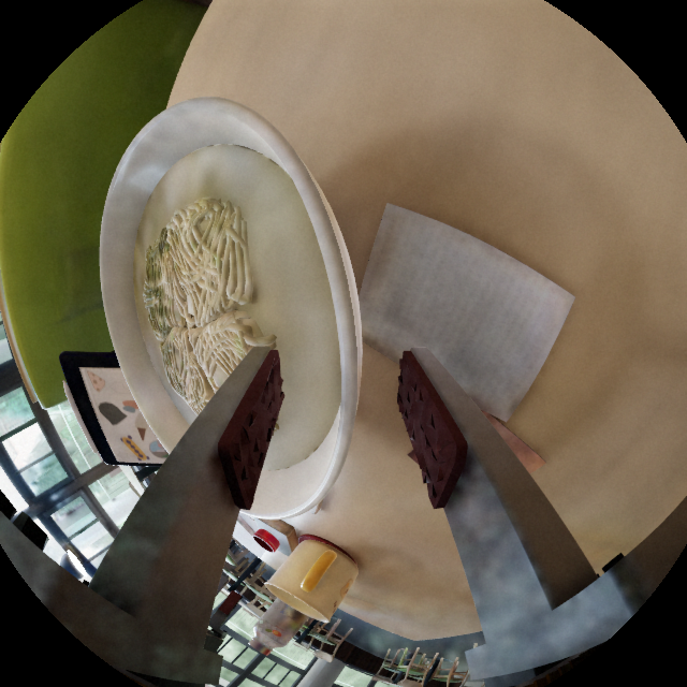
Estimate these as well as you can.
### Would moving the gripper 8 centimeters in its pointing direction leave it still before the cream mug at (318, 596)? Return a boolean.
false

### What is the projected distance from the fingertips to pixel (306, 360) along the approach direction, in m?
Roughly 0.021 meters.

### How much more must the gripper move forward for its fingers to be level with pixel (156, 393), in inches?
That'd be 3.3 inches.

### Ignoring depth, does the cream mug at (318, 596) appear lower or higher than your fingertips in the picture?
The cream mug at (318, 596) is lower in the picture.

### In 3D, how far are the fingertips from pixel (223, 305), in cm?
roughly 6.2 centimeters

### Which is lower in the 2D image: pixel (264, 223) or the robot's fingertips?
The robot's fingertips are lower in the 2D image.

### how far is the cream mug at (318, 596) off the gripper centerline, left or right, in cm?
Should be 2.7 centimeters left.

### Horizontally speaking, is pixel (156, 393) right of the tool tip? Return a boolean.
false

